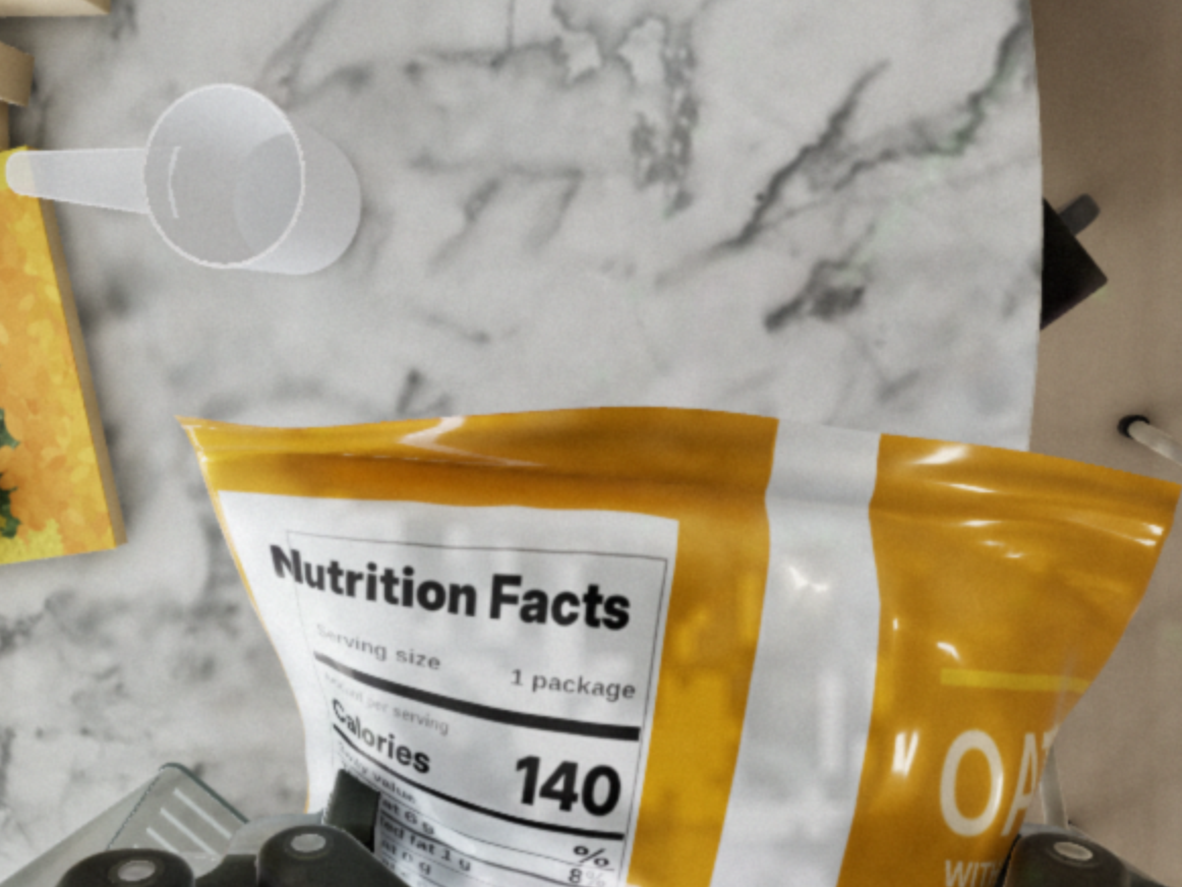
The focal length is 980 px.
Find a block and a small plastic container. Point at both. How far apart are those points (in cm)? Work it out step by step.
Block: at (11, 76), depth ~ 30.2 cm
Small plastic container: at (226, 190), depth ~ 30.1 cm
Offset in the image plane ~ 7.6 cm
Depth offset = 30.2 - 30.1 = 0.1 cm
Straight-line distance = sqrt(offset in the image plane**2 + depth offset**2) = sqrt(7.6**2 + 0.1**2) = 7.6 cm
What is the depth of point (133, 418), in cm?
33.0
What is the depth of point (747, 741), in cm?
11.4
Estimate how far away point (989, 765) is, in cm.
11.5
